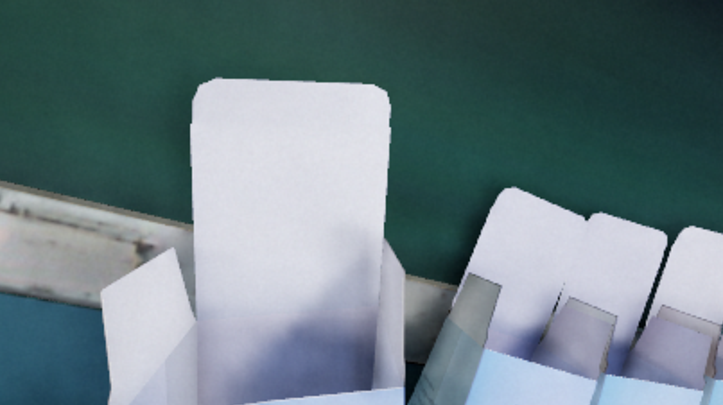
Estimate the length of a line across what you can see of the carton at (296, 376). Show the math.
Physical size ≈ 6.7 cm
Edge pixels: (109, 376), (405, 376)
Size in pixels = 405 − 109 = 296 px
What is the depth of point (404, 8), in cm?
21.5
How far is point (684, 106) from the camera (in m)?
0.27
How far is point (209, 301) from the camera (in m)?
0.14
